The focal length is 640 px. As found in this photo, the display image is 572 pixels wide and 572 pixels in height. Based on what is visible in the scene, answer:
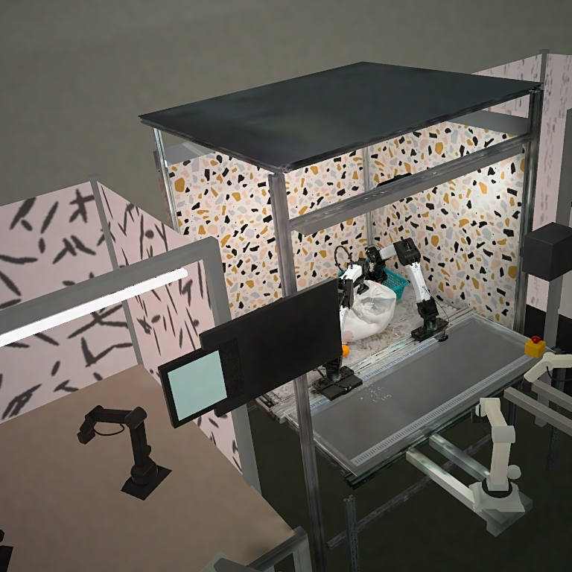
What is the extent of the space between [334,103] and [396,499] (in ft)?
6.073

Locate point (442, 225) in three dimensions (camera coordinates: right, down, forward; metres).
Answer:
(0.819, -0.317, 3.356)

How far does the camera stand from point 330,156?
83.00 inches

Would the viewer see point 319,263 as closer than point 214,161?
No

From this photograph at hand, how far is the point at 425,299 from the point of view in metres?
3.128

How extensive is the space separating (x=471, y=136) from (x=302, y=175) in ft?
2.927

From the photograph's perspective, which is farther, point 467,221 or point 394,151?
point 394,151

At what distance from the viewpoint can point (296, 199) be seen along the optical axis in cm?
346.7

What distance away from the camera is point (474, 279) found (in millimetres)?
3279

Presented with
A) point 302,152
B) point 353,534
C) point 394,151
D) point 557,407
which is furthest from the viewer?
point 394,151

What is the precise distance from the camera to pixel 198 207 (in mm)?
3122

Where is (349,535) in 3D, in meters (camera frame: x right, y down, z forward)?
(0.246, 0.964, 2.487)

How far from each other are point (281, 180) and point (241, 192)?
4.088ft

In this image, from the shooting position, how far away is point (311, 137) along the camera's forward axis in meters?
2.237

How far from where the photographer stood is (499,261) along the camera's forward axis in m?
3.104

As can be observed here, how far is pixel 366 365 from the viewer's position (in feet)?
9.918

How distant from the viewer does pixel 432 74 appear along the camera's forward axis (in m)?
2.953

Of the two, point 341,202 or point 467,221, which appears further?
point 467,221

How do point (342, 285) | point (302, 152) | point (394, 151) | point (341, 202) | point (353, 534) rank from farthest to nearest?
1. point (394, 151)
2. point (342, 285)
3. point (353, 534)
4. point (341, 202)
5. point (302, 152)

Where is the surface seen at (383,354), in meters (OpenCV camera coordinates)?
(0.469, 0.326, 3.078)

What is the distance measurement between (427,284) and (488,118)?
3.353ft

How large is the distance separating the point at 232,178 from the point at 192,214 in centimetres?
27.4

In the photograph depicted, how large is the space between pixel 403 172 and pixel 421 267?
0.535 m
